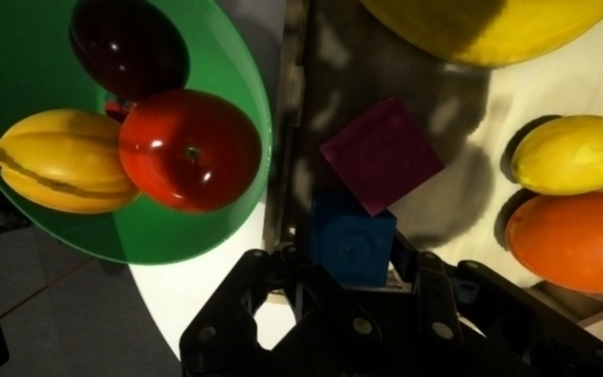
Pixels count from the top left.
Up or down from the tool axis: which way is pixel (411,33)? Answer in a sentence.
In gripper coordinates, pointing straight at pixel (411,33) requires the gripper to move up.
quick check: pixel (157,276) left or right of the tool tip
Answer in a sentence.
Horizontally, pixel (157,276) is offset from the gripper to the left.
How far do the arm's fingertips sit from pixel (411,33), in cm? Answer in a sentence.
Pixel (411,33) is located 14.8 cm from the end effector's fingertips.
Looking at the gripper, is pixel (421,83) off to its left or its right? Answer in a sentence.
To line up with pixel (421,83), the gripper must shift right.
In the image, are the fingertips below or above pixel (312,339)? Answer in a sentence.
In the image, the fingertips are above pixel (312,339).
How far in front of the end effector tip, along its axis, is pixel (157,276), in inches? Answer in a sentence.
To be level with pixel (157,276), the gripper must still advance 1.3 in.
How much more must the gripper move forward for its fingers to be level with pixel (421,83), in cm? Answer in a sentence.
To be level with pixel (421,83), the gripper must still advance 2.4 cm.
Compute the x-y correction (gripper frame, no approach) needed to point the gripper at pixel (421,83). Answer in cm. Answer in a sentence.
To center pixel (421,83) on the tool axis, the gripper moves 5.9 cm right and 11.6 cm up.
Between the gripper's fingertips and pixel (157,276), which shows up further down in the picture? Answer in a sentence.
Pixel (157,276) is further down in the picture.
